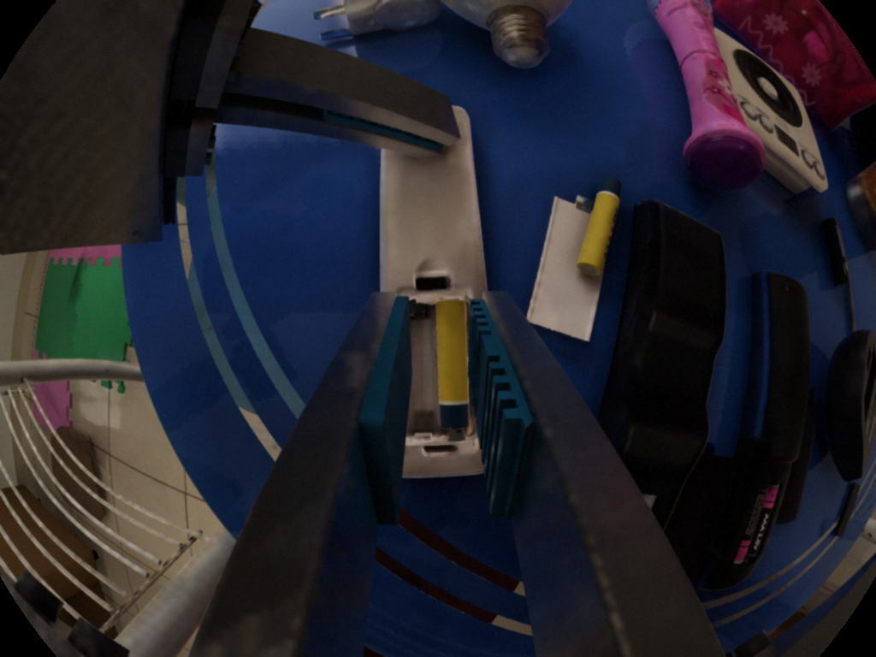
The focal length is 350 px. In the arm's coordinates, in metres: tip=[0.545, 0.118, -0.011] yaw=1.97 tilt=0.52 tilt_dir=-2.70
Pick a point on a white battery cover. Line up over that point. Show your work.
White battery cover: at (559, 300)
Spot straight below the gripper: (440, 344)
Offset right in the image ≈ 0.046 m
Offset up in the image ≈ 0.016 m
Image right, in the arm's axes = (cos(yaw), sin(yaw)) = (cos(1.97), sin(1.97)) = (-0.389, 0.921)
Image up, in the arm's axes = (-sin(yaw), cos(yaw)) = (-0.921, -0.389)
Move = offset right × image right + offset up × image up = 0.046 × (-0.389, 0.921) + 0.016 × (-0.921, -0.389) = (-0.033, 0.036) m
Target = tip + move = (0.545, 0.118) + (-0.033, 0.036) = (0.512, 0.154) m
Length of the move = √((-0.033)² + 0.036²) = 0.049 m
Lined up before moving (within 0.02 m)? 0.049 ≥ 0.02, so no
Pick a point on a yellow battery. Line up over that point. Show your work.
Yellow battery: at (612, 190)
Spot straight below the gripper: (440, 344)
Offset right in the image ≈ 0.070 m
Offset up in the image ≈ 0.061 m
Image right, in the arm's axes = (cos(yaw), sin(yaw)) = (cos(1.97), sin(1.97)) = (-0.389, 0.921)
Image up, in the arm's axes = (-sin(yaw), cos(yaw)) = (-0.921, -0.389)
Move = offset right × image right + offset up × image up = 0.070 × (-0.389, 0.921) + 0.061 × (-0.921, -0.389) = (-0.083, 0.041) m
Target = tip + move = (0.545, 0.118) + (-0.083, 0.041) = (0.462, 0.159) m
Length of the move = √((-0.083)² + 0.041²) = 0.093 m
Lined up before moving (within 0.02 m)? 0.093 ≥ 0.02, so no
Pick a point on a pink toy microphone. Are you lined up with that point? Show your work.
Pink toy microphone: at (720, 158)
Spot straight below the gripper: (440, 344)
Offset right in the image ≈ 0.128 m
Offset up in the image ≈ 0.080 m
Image right, in the arm's axes = (cos(yaw), sin(yaw)) = (cos(1.97), sin(1.97)) = (-0.389, 0.921)
Image up, in the arm's axes = (-sin(yaw), cos(yaw)) = (-0.921, -0.389)
Move = offset right × image right + offset up × image up = 0.128 × (-0.389, 0.921) + 0.080 × (-0.921, -0.389) = (-0.123, 0.087) m
Target = tip + move = (0.545, 0.118) + (-0.123, 0.087) = (0.422, 0.205) m
Length of the move = √((-0.123)² + 0.087²) = 0.151 m
Lined up (within 0.02 m)? 0.151 ≥ 0.02, so no
